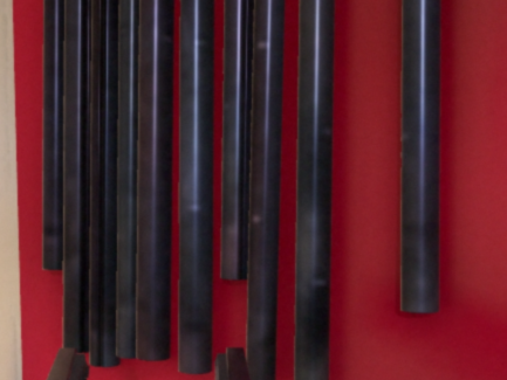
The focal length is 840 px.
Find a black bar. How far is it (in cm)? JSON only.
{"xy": [321, 119], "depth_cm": 25.7}
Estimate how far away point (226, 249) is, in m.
0.275
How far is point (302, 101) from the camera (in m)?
0.259
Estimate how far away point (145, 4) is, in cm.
28.9
